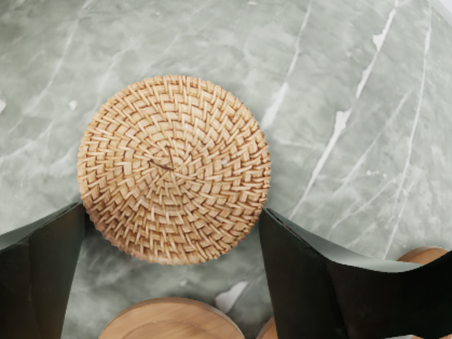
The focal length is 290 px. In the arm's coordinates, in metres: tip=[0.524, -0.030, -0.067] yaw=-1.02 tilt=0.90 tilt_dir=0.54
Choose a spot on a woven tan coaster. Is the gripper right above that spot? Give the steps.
Woven tan coaster: pixel (168, 192)
Going straight down, the gripper lands at: (172, 203)
Offset right in the picture ≈ -0.003 m
Offset up in the picture ≈ 0.005 m
Picture right, in the arm's axes = (cos(yaw), sin(yaw)) = (cos(-1.02), sin(-1.02)) = (0.523, -0.852)
Picture up, in the arm's axes = (-sin(yaw), cos(yaw)) = (0.852, 0.523)
Move = offset right · picture right + offset up · picture up = -0.003 · (0.523, -0.852) + 0.005 · (0.852, 0.523) = (0.003, 0.005) m
New position = tip + move = (0.524, -0.030) + (0.003, 0.005) = (0.527, -0.025) m
Length of the move = √(0.003² + 0.005²) = 0.006 m
Lined up (within 0.02 m)? 0.006 < 0.02, so yes
